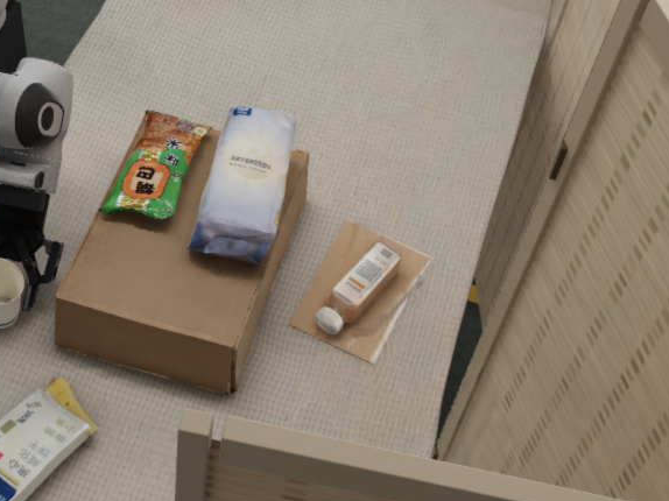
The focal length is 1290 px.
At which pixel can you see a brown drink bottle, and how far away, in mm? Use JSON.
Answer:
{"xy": [350, 293], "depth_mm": 1866}

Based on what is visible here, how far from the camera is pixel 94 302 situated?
68.12 inches

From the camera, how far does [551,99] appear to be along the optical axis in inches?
89.16

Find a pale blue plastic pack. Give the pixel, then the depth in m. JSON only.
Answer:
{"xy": [243, 232], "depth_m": 1.711}

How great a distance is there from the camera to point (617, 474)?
118.7cm

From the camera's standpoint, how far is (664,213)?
101.3 centimetres

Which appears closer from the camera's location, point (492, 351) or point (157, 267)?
point (492, 351)

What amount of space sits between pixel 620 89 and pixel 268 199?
0.763m

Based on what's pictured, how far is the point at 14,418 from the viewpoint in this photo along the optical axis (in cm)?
170.0

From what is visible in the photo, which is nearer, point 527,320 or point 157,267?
point 527,320

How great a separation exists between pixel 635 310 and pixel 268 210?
2.385ft

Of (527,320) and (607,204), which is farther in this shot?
(527,320)

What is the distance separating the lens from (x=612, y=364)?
3.773ft

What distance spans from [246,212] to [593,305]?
0.659 metres

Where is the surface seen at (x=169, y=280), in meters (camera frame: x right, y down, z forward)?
(-0.225, 0.041, 1.763)

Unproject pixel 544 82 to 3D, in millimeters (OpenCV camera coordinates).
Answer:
(378, -302, 2309)

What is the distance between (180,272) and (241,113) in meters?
0.237

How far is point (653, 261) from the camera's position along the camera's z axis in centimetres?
104.5

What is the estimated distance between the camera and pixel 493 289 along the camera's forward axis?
2656 mm

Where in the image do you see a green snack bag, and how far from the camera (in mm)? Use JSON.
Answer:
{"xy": [150, 157], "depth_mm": 1840}
